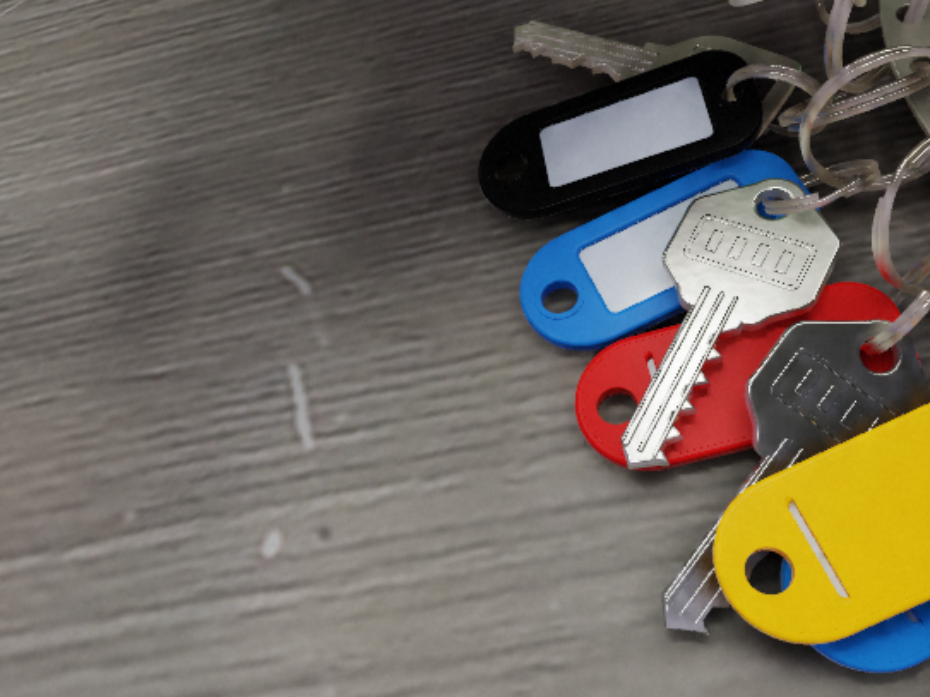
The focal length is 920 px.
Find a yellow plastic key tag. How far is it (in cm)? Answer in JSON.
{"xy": [876, 536], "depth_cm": 11.8}
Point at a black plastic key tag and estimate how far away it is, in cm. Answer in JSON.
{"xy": [566, 154], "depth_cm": 16.3}
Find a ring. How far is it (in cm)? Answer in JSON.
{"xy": [833, 41], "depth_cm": 13.5}
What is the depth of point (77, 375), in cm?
17.2
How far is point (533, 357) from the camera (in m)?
0.153
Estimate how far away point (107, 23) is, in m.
0.217
